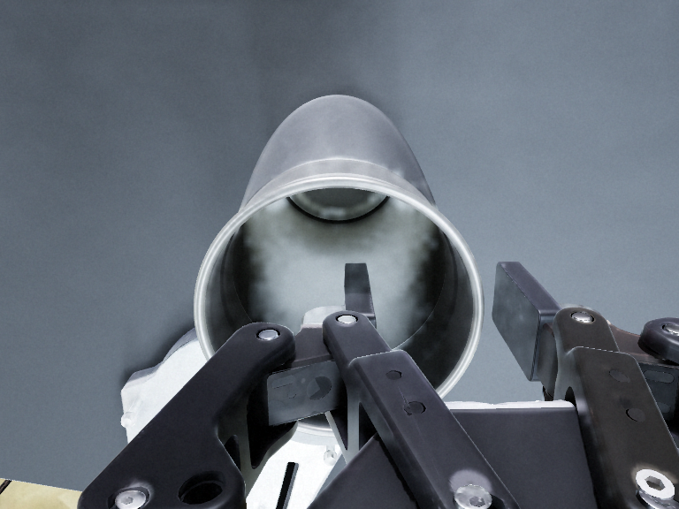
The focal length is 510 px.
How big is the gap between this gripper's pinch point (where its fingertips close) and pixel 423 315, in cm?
2.8

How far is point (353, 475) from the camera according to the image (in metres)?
0.08

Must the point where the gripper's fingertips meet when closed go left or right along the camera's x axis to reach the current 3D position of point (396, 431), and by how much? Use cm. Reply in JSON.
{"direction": "left", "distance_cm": 2.0}

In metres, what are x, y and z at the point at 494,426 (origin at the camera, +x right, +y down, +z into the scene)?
(0.027, 0.030, 0.090)

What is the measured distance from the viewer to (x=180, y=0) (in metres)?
0.32

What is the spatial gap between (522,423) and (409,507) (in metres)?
0.03

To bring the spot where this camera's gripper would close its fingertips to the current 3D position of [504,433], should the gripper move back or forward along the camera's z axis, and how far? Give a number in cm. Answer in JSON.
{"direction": "back", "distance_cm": 8.1}

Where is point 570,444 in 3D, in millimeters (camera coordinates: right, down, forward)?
(39, 32, 86)

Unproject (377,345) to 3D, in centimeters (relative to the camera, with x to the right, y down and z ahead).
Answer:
(0.8, 2.0, 11.0)

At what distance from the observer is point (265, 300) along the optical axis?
21.5cm

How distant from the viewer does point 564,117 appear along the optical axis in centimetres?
34.8

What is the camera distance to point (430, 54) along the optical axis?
0.33 m

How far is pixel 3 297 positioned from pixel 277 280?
0.910 ft

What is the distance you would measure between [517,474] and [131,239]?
354mm

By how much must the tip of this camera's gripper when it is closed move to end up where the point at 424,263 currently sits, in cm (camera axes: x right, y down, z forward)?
(0.9, -0.7, 5.7)

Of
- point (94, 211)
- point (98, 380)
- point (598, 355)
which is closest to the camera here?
point (598, 355)

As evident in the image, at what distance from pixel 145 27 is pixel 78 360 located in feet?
0.87

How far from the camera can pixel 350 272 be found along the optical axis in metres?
0.15

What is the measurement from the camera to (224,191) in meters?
0.36

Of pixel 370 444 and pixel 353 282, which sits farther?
pixel 353 282

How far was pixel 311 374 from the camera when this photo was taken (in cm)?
11.7

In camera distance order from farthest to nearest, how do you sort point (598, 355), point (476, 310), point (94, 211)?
point (94, 211) → point (476, 310) → point (598, 355)

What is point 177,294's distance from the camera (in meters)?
0.40

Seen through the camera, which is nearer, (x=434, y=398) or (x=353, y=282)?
(x=434, y=398)

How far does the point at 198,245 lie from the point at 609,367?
0.33 m

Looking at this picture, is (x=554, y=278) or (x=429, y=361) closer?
(x=429, y=361)

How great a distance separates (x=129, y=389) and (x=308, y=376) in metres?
0.33
